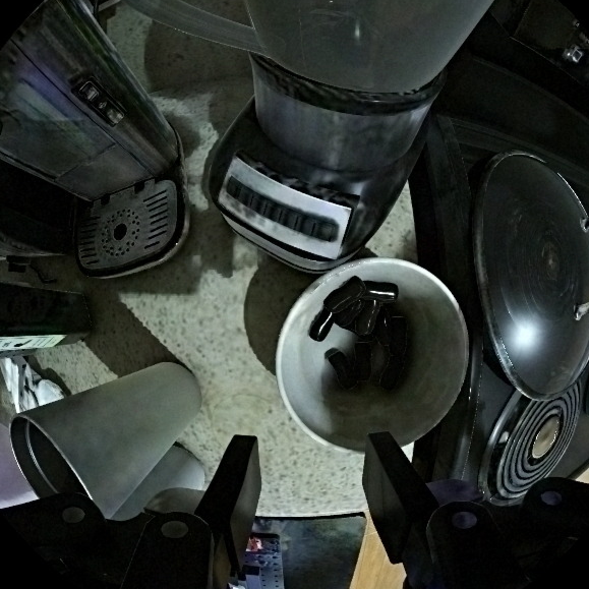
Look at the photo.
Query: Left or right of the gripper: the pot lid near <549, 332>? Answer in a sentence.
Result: For the pot lid, it's right.
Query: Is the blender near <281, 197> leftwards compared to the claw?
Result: yes
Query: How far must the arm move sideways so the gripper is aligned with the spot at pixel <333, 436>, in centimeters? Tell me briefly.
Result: Probably 2.2 cm to the right.
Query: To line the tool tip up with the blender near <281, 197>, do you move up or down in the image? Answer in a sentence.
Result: It has to go up to point at the blender near <281, 197>.
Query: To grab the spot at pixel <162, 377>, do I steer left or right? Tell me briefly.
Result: Left!
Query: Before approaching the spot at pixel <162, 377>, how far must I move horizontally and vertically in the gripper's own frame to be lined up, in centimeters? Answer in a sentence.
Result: The alignment correction needed for the spot at pixel <162, 377> in the gripper's own frame is 12.7 cm to the left and 1.8 cm down.
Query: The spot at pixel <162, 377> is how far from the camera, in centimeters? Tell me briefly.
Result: Approximately 19.9 cm.
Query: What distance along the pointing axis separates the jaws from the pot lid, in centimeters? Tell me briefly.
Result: Still 10.1 cm.
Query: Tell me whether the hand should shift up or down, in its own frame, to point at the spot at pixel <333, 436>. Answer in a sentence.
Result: In the gripper's own frame, pointing straight at the spot at pixel <333, 436> requires the gripper to move down.
